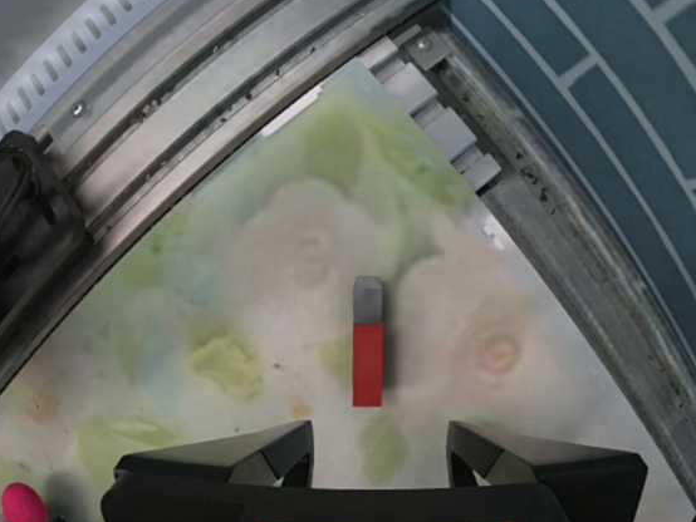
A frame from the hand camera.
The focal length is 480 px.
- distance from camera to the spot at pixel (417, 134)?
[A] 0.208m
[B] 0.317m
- A
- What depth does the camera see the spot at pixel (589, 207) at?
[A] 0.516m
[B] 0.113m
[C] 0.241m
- C
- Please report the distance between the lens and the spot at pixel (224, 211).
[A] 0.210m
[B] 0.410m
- A
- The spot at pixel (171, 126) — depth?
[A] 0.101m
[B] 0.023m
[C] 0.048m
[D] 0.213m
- D
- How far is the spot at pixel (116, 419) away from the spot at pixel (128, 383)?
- 0.022m.
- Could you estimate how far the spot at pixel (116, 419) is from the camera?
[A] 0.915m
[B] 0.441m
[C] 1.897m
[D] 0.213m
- D
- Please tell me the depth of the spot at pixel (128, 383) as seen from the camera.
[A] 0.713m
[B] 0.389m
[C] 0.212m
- C
